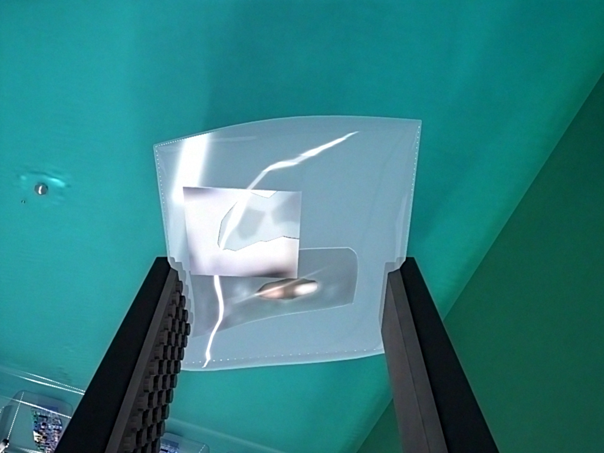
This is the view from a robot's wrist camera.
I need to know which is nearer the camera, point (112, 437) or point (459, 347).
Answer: For point (112, 437) versus point (459, 347), closer to the camera is point (112, 437).
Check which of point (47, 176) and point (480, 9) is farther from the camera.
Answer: Of point (47, 176) and point (480, 9), the more remote from the camera is point (47, 176).
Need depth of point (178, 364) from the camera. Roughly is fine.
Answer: The camera sees point (178, 364) at a depth of 0.11 m.
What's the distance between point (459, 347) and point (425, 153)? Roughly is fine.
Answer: The estimated distance from point (425, 153) to point (459, 347) is 0.08 m.
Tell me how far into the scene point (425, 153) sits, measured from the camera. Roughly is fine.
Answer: Point (425, 153) is at a depth of 0.13 m.
